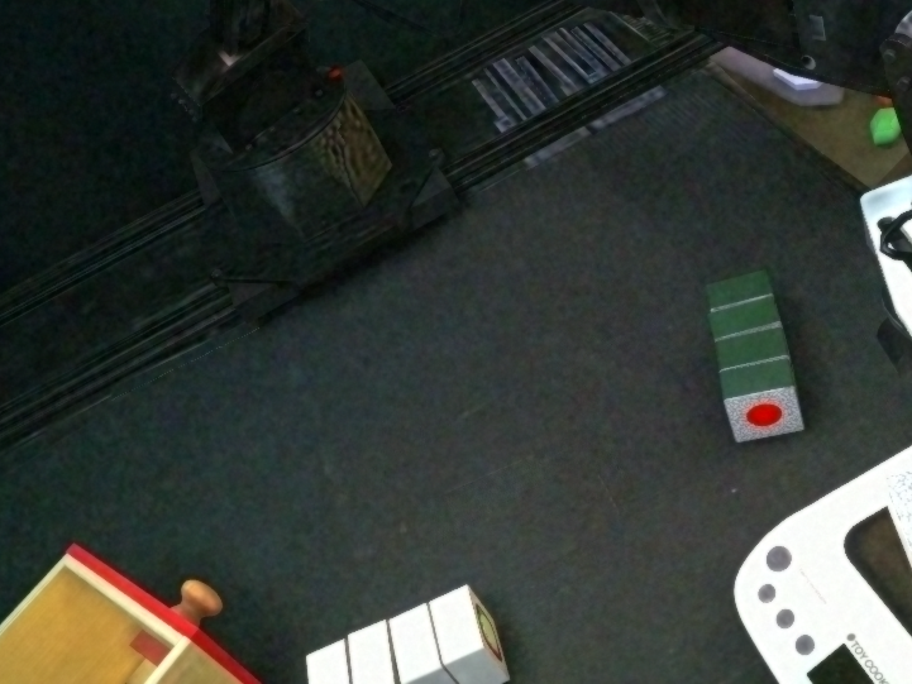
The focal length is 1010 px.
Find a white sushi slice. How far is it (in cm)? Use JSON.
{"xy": [411, 623], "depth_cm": 49.3}
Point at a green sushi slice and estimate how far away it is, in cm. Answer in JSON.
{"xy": [764, 319], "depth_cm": 55.1}
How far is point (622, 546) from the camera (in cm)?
52.7
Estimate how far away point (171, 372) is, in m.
0.771
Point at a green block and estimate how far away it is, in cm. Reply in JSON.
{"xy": [760, 393], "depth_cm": 51.8}
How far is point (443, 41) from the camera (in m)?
0.983
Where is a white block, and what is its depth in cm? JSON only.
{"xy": [450, 612], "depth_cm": 49.0}
